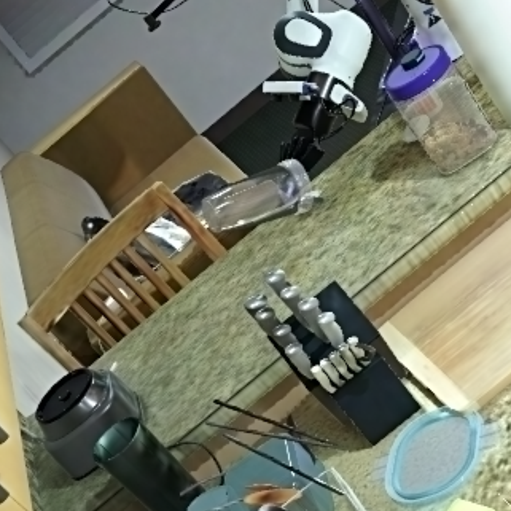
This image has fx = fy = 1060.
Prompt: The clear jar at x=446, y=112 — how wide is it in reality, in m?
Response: 0.11 m

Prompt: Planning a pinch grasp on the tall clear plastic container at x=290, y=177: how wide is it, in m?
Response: 0.09 m

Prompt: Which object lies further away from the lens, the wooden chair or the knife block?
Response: The wooden chair

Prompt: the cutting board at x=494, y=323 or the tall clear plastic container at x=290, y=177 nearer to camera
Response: The cutting board

